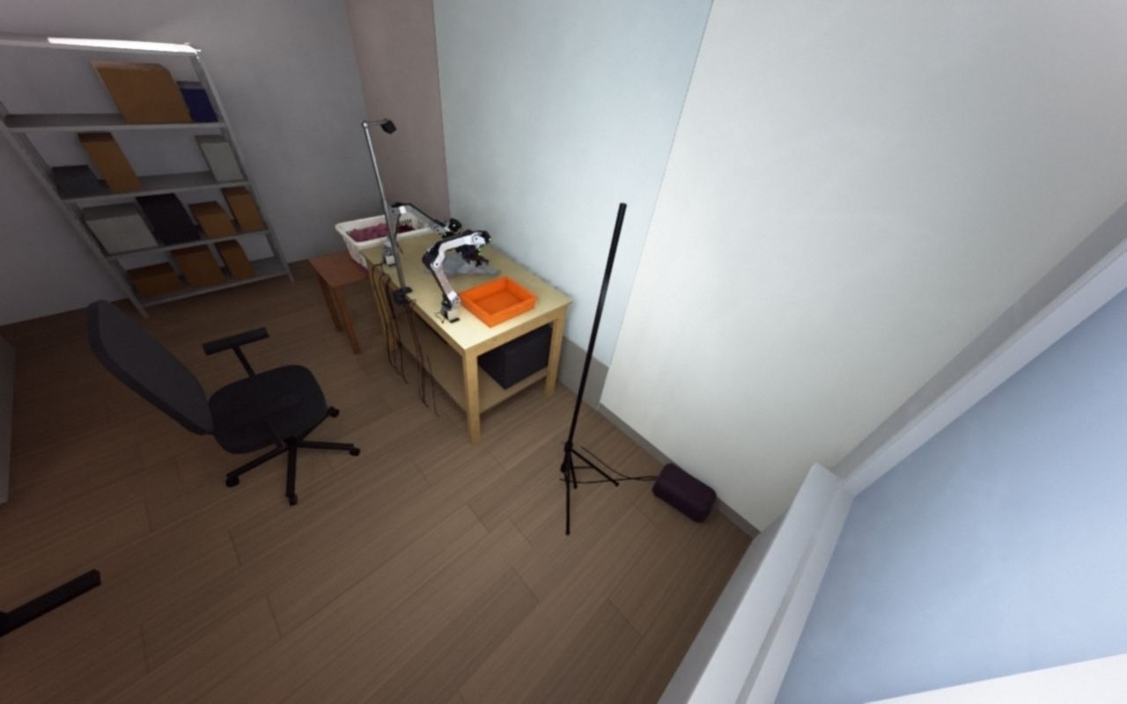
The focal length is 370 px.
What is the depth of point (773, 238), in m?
1.435
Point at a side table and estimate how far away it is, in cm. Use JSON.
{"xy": [330, 270], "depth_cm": 254.7}
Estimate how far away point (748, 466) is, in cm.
194.7
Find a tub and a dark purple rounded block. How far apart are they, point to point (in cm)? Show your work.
Tub: pixel (497, 302), depth ≈ 212.2 cm
Dark purple rounded block: pixel (684, 498), depth ≈ 209.9 cm
Gap in the image plane ≈ 156.0 cm
Depth gap = 212.2 - 209.9 = 2.3 cm
Distance = sqrt(gap in the image plane^2 + depth gap^2) = sqrt(156.0^2 + 2.3^2) = 156.0 cm
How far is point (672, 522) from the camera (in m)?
2.146
